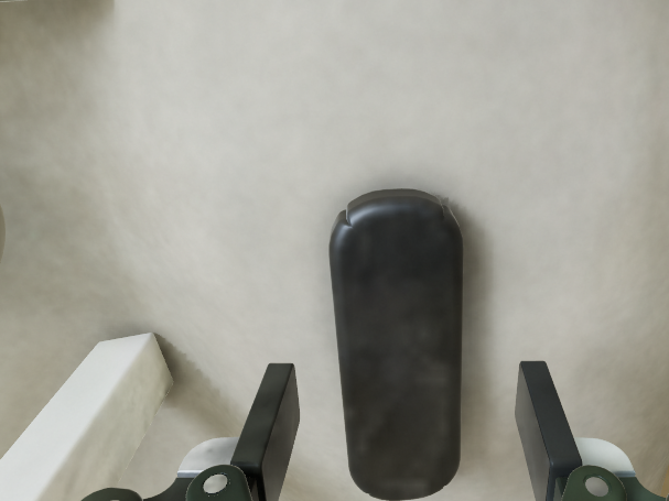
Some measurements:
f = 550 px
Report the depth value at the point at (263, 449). 13.1 centimetres from the camera.
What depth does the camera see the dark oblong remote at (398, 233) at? That's 15.1 centimetres.
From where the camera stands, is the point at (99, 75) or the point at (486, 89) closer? The point at (486, 89) is closest.
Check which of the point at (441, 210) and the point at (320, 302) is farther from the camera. The point at (320, 302).
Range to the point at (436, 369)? 17.1 centimetres from the camera.
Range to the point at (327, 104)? Close to 15.2 centimetres.
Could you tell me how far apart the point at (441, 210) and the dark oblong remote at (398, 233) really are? Straight line: 1.3 centimetres.
